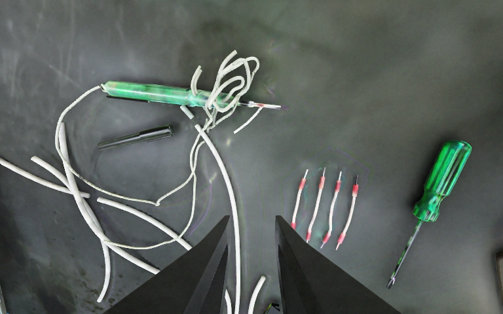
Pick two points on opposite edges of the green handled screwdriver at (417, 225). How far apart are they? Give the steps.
Real size ~ 14.3 cm
Opposite edges: (386, 288), (460, 140)
Size in the image = sqrt((460 - 386)**2 + (288 - 140)**2) = 165 px
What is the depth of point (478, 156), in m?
0.158
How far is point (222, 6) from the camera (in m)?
0.153
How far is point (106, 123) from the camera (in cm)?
18.9
